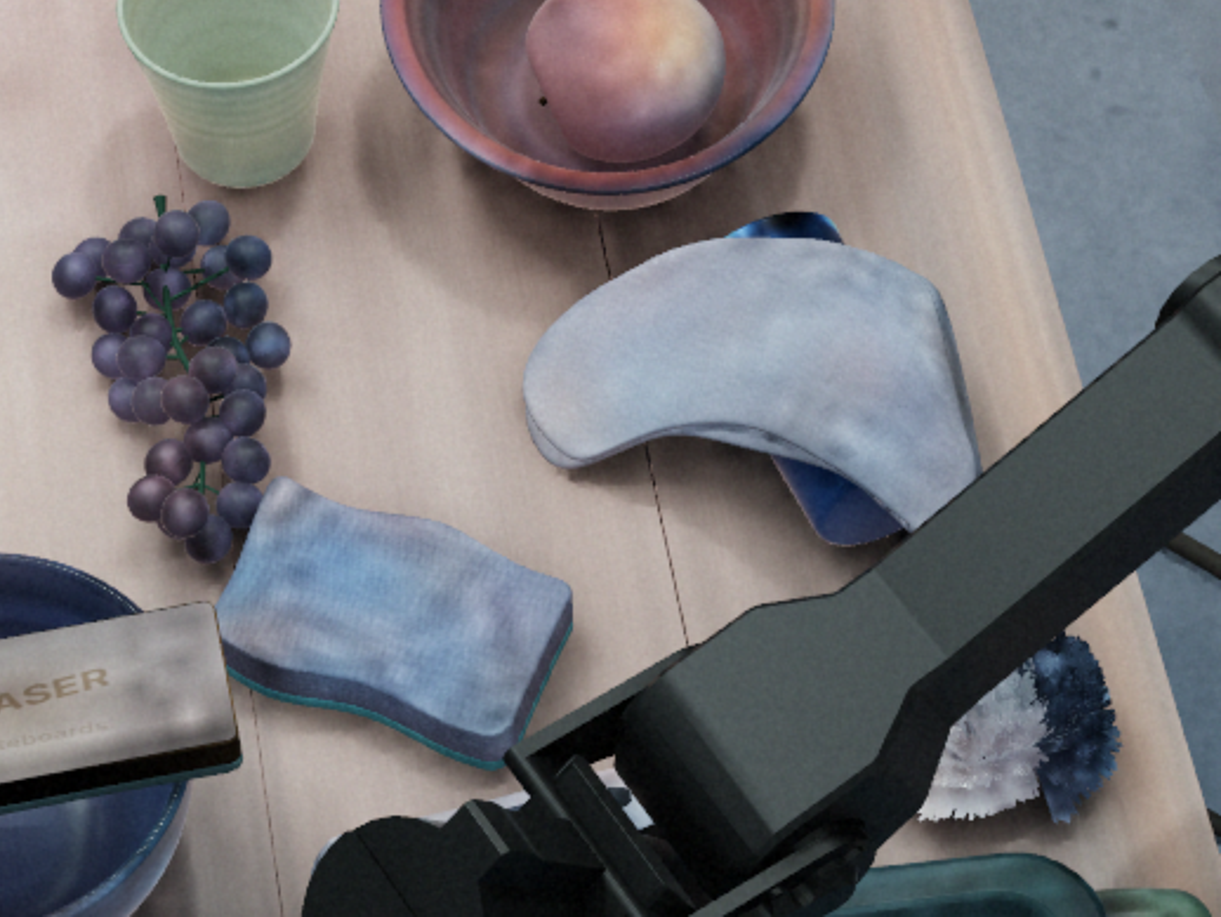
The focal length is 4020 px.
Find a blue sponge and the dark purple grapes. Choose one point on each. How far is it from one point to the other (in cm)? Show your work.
Blue sponge: pixel (373, 625), depth ≈ 134.0 cm
Dark purple grapes: pixel (147, 505), depth ≈ 136.5 cm
Gap across the image ≈ 8.7 cm
Depth gap = 136.5 − 134.0 = 2.5 cm
Straight-line distance = √(gap across the image² + depth gap²) = √(8.7² + 2.5²) = 9.1 cm
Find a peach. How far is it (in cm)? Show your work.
Position in the image: (604, 93)
Edges: (551, 112), (705, 9)
Apparent size = √((705 − 551)² + (112 − 9)²) = 185 px
Actual size ≈ 6.6 cm
Depth = focal length × actual size ÷ apparent size = 4020 × 6.6 ÷ 185 = 143.4 cm
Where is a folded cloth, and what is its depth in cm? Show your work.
Position in the image: (701, 352)
Edges: (549, 328), (970, 405)
Apparent size = √((970 − 549)² + (405 − 328)²) = 428 px
Actual size ≈ 15.1 cm
Depth = focal length × actual size ÷ apparent size = 4020 × 15.1 ÷ 428 = 141.8 cm
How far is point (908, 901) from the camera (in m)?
1.222
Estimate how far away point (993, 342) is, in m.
1.427
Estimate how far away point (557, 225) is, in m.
1.464
